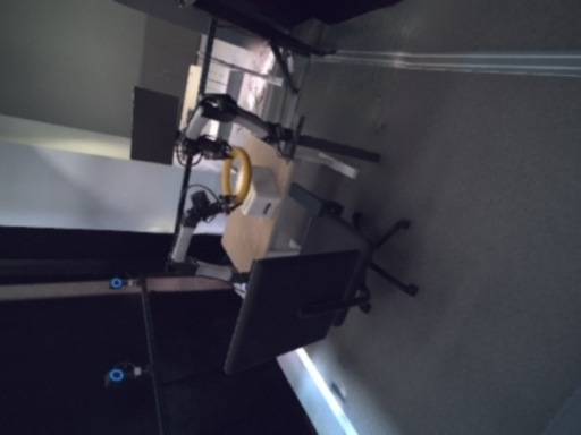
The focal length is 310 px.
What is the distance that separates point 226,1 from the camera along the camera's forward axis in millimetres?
2354

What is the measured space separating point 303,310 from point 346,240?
0.42 metres

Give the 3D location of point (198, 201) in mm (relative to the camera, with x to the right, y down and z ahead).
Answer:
(-415, -74, 1370)

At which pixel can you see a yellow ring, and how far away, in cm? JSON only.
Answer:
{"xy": [249, 170], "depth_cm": 138.8}

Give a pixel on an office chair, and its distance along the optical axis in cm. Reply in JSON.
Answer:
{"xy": [308, 298], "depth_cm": 107.8}

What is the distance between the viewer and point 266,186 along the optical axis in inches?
58.81

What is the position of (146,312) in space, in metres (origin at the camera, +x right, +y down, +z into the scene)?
(-1.057, 0.698, 2.250)

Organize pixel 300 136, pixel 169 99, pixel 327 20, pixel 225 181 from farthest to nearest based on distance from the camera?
pixel 169 99
pixel 327 20
pixel 225 181
pixel 300 136

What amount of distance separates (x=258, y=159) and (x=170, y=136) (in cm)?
144.0

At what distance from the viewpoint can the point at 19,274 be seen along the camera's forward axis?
2129 millimetres

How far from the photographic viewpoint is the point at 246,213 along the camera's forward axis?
1506mm

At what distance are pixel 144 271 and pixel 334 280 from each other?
6.581 feet

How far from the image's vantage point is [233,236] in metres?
1.99

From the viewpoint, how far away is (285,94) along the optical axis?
8.842ft

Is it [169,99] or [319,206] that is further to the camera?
[169,99]

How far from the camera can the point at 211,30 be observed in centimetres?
208.4

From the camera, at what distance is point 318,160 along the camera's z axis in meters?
1.98

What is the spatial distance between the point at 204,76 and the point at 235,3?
0.70m

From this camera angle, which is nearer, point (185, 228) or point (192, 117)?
point (192, 117)
